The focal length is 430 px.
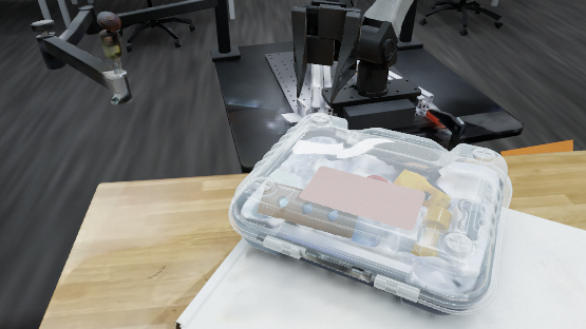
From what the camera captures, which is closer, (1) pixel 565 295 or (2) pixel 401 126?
(1) pixel 565 295

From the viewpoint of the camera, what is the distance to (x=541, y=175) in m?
0.800

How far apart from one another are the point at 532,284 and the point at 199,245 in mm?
447

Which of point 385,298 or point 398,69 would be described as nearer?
point 385,298

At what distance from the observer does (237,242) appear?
2.201ft

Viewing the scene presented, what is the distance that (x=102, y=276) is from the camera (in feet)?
2.024

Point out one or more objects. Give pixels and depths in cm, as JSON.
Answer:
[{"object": "clear tool case", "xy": [383, 237], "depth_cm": 42.1}]

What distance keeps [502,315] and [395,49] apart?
538mm

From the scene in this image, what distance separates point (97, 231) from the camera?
0.691 metres

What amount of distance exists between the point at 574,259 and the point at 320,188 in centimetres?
29.8

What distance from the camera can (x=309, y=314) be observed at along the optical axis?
0.441 m

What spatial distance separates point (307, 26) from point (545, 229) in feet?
1.382

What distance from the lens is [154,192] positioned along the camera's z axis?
769 mm

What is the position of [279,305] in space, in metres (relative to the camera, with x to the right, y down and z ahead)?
(-0.014, 0.147, 0.449)

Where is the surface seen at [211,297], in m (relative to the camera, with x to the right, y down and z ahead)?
(-0.087, 0.143, 0.460)

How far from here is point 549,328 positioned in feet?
1.400

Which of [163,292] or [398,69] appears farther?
[398,69]

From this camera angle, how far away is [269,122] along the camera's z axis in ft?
3.109
